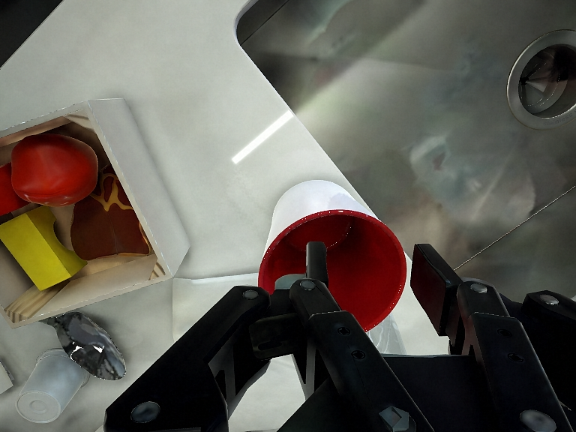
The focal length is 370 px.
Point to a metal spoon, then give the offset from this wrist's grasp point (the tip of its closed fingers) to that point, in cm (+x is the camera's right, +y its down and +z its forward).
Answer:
(92, 356), offset (-22.1, 11.3, 18.7)

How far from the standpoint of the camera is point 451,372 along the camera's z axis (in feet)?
0.289

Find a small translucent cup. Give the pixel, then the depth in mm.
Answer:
(40, 405), 325 mm

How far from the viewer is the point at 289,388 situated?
0.374m

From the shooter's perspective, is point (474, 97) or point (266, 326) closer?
point (266, 326)

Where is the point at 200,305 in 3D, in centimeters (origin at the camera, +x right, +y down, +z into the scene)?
(-8.0, 8.2, 34.1)

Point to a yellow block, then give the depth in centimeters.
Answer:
(31, 230), 28.6 centimeters

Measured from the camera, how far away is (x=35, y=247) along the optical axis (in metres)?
0.290

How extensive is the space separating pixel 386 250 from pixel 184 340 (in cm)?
17.5

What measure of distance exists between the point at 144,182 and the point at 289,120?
0.121 meters

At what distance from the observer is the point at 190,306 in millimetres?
342

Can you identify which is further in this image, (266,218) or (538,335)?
(266,218)

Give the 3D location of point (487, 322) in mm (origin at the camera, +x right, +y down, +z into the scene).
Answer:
(50, 27, 94)

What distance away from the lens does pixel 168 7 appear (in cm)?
27.0

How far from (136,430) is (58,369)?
341 mm

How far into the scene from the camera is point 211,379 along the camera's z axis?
0.266ft

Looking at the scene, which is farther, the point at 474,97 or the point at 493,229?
the point at 493,229

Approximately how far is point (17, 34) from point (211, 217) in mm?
218

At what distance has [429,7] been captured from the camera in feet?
1.412

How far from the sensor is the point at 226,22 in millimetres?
274
